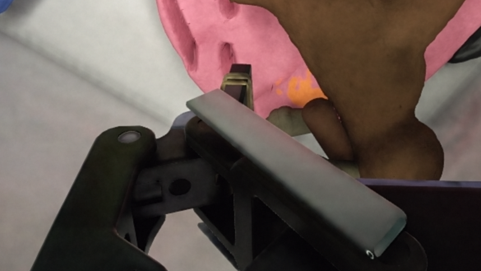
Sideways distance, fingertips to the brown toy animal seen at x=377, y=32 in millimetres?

7 millimeters right.

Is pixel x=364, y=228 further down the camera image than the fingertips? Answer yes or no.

Yes.

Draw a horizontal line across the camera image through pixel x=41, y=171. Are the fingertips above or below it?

Above.

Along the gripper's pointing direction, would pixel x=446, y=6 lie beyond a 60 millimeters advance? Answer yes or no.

No.

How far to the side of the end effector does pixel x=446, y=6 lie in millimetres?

36 millimeters right.

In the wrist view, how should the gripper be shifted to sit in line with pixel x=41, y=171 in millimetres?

141 millimeters left, 52 millimeters down.

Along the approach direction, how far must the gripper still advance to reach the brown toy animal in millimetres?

Approx. 25 millimeters.

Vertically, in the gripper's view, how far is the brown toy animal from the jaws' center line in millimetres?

9 millimeters up.

